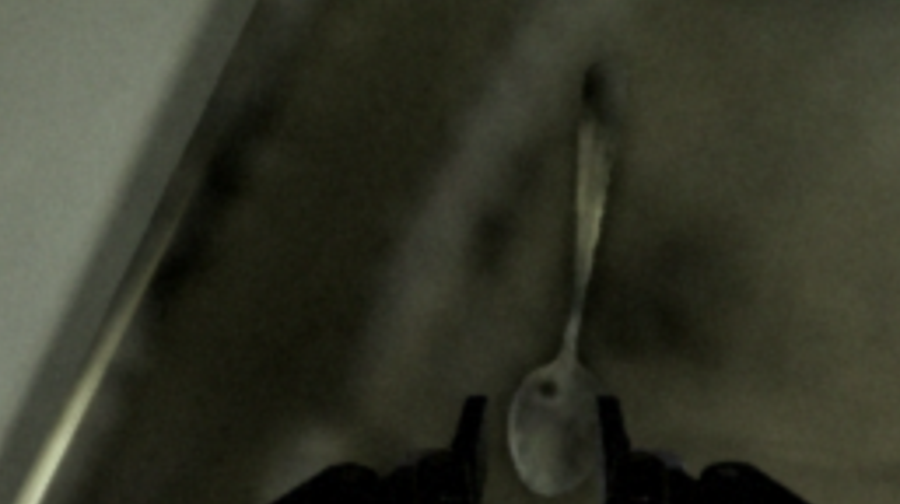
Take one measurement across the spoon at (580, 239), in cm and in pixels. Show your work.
Real span ≈ 15.5 cm
Opposite edges: (544, 492), (606, 59)
Span in the image = √((606 − 544)² + (492 − 59)²) = 437 px
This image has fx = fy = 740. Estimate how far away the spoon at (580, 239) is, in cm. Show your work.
Depth = focal length × real span / span in the image = 740 × 15.5 / 437 = 26.2 cm
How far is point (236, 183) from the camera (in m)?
0.156
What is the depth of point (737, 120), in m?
0.252
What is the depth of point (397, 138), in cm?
23.1
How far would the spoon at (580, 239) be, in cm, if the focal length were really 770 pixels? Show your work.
Depth = focal length × real span / span in the image = 770 × 15.5 / 437 = 27.3 cm
